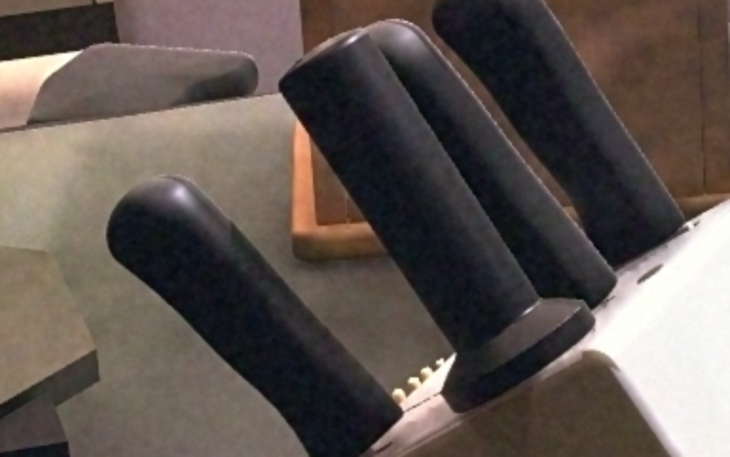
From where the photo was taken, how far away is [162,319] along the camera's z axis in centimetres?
75.6

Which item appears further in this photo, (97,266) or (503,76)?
(97,266)

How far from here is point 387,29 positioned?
0.37 metres

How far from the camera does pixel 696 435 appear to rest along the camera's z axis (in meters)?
0.35

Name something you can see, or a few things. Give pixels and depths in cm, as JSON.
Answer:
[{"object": "toy sharpening steel", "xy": [446, 268], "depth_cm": 35.0}, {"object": "toy knife", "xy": [342, 425], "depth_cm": 36.5}]

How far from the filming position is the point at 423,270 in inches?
13.82

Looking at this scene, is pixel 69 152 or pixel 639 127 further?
pixel 69 152

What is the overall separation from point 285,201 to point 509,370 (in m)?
0.52

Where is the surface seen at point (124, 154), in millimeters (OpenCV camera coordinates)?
(-92, -28, 930)

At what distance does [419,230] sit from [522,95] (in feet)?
0.17

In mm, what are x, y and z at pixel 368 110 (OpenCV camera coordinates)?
(1, -17, 348)

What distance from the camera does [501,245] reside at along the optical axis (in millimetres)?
354

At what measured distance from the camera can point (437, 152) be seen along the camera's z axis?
0.35 metres

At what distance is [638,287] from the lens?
1.202ft

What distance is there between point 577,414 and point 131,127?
0.64 metres

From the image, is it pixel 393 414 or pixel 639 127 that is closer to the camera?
pixel 393 414

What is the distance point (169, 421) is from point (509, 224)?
0.33m

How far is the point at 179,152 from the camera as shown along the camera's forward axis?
92.7cm
